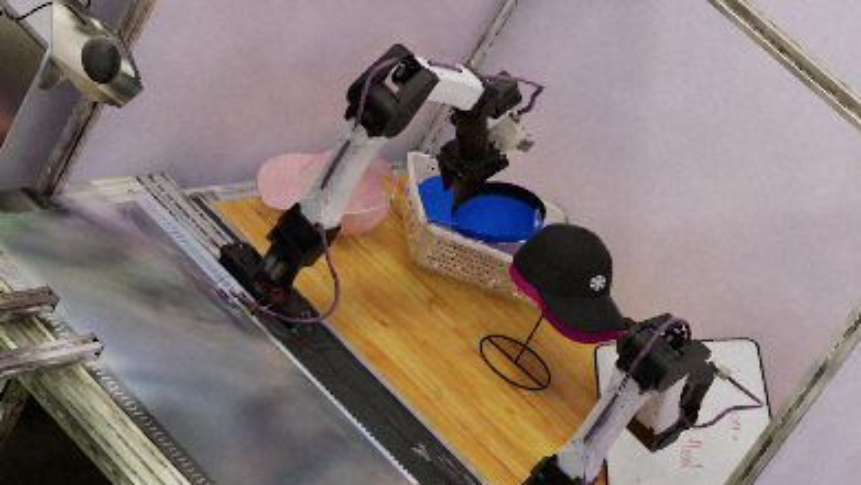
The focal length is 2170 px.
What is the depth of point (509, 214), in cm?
412.6
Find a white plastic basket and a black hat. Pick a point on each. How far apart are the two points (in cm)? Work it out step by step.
White plastic basket: pixel (412, 219), depth ≈ 397.2 cm
Black hat: pixel (562, 261), depth ≈ 369.8 cm
Offset in the image plane ≈ 28.6 cm
Depth offset = 397.2 - 369.8 = 27.4 cm
Distance = √(offset in the image plane² + depth offset²) = √(28.6² + 27.4²) = 39.6 cm
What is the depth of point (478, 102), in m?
3.624
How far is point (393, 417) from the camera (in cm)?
351.4
